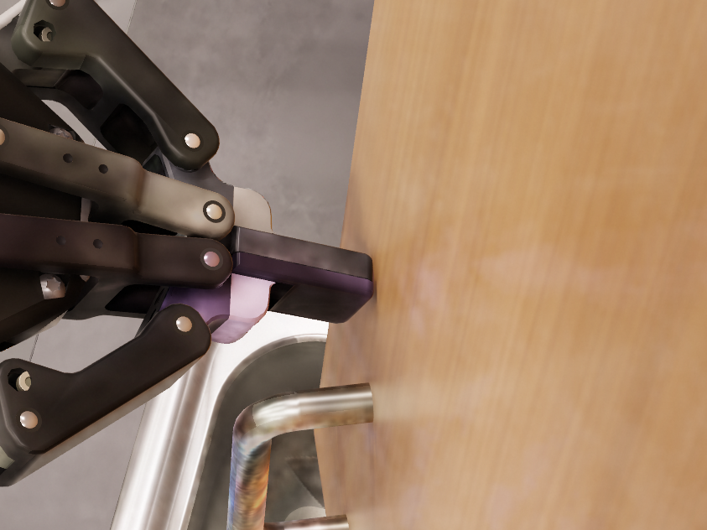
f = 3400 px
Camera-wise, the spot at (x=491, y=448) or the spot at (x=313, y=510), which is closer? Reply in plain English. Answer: I'd say the spot at (x=491, y=448).
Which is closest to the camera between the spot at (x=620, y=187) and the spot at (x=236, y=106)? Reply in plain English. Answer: the spot at (x=620, y=187)
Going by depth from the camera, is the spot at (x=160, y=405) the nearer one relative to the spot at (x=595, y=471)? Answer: no
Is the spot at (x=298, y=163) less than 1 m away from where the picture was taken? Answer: no
